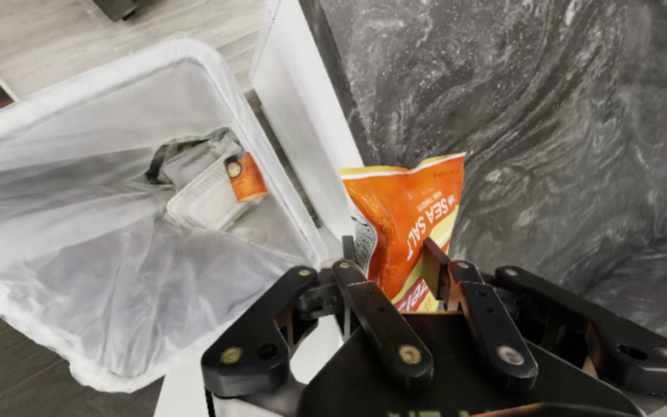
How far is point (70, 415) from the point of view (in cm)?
105.9

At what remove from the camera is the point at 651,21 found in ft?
1.023

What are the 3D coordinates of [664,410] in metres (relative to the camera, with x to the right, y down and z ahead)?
(0.086, 0.052, 0.068)

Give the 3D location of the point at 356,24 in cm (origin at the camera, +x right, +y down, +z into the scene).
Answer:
(1.8, -14.2, 20.2)

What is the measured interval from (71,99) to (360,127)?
304mm

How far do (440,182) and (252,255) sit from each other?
1.283 feet

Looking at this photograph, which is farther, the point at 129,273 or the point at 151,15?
the point at 151,15

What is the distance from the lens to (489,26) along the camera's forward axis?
9.49 inches

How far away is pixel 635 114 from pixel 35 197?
860 millimetres

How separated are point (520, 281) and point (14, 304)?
50.0cm

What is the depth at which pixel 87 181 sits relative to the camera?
0.507 m

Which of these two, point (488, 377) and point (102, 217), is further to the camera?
point (102, 217)

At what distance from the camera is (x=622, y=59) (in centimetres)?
31.4

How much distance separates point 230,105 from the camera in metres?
0.327

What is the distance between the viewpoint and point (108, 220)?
47.7 centimetres

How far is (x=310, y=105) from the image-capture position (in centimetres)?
41.3

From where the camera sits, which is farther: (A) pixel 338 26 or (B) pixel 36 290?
(B) pixel 36 290

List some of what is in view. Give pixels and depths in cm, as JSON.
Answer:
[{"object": "orange cylindrical container", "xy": [249, 181], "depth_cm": 60.7}, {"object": "white panel", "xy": [269, 18], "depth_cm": 37.4}]
